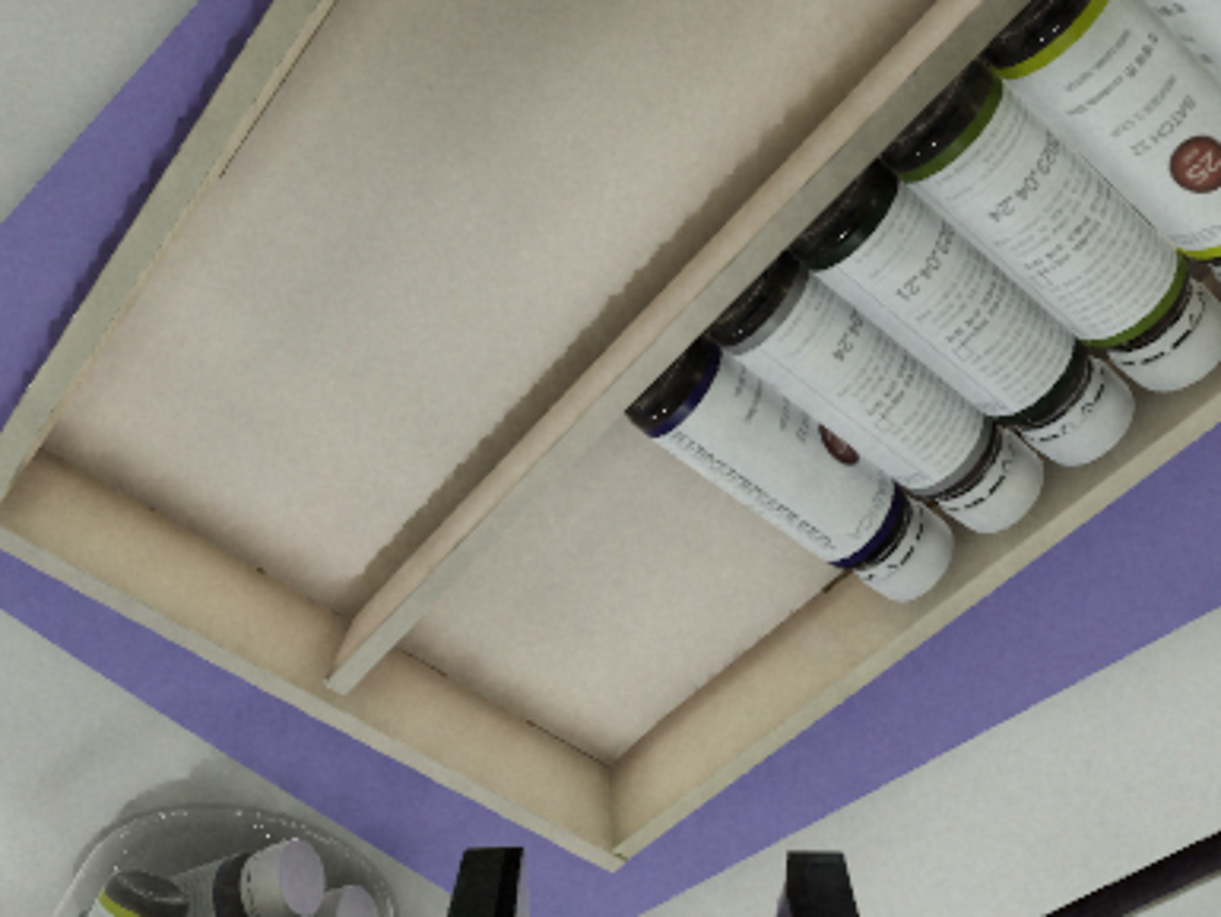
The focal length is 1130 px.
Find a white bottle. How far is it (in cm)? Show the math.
Pixel: (864, 233)
Opposite edges: (907, 349), (988, 258)
Size in the image = sqrt((988 - 907)**2 + (349 - 258)**2) = 122 px
Real size ~ 2.3 cm
Distance from the camera = focal length * real size / size in the image = 1130 * 2.3 / 122 = 21.3 cm
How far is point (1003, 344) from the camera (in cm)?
21.3
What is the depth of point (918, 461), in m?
0.23
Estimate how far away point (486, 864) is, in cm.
12.6
